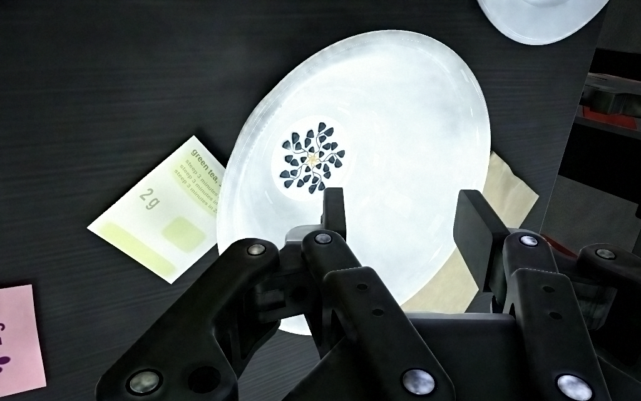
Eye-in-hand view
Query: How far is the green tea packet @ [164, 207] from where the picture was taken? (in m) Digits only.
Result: 0.21
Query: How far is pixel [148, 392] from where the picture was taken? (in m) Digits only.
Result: 0.08
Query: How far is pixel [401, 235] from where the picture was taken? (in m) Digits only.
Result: 0.25
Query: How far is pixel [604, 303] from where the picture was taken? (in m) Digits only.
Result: 0.12
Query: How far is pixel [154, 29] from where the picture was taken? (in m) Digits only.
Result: 0.19
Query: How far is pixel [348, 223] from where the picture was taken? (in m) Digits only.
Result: 0.26
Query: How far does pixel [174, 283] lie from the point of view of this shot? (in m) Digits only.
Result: 0.24
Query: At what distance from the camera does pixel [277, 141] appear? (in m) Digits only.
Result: 0.23
